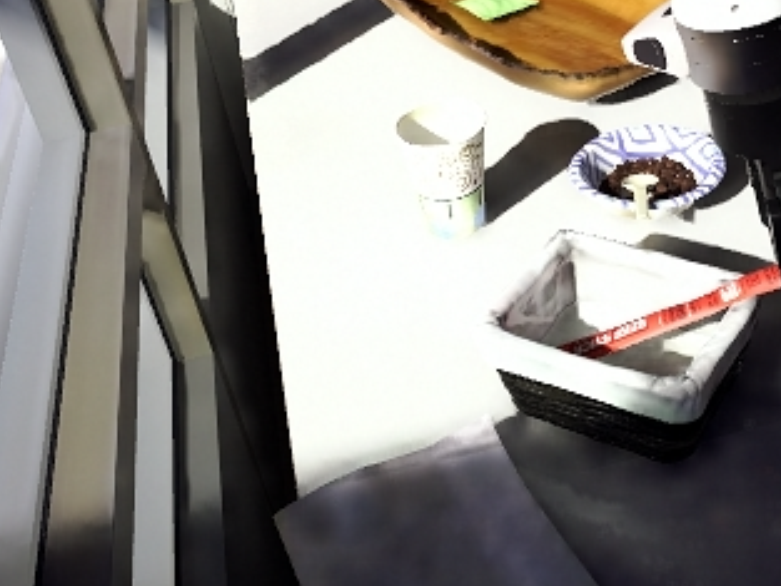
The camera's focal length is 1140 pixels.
Question: Longest visible extent of the white patterned paper cup at (452, 188) in inches? Roughly is fine.
Answer: 5

Question: How wide should I open the fingers to get around the white patterned paper cup at (452, 188) in inches? Roughly is fine.
Answer: 3

Question: For this photo, is the basket at (605, 417) or the patterned paper bowl at (712, 158) closer to the camera?
Answer: basket

